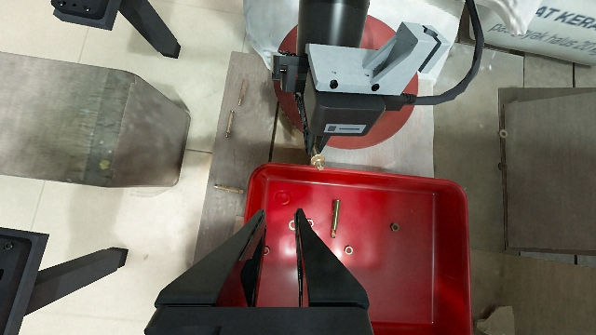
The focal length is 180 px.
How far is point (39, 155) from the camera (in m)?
0.281
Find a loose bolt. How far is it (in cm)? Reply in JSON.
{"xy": [334, 229], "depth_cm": 28.6}
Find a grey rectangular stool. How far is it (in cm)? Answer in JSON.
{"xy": [113, 113], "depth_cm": 29.5}
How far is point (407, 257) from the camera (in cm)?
29.7
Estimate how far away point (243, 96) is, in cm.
41.1
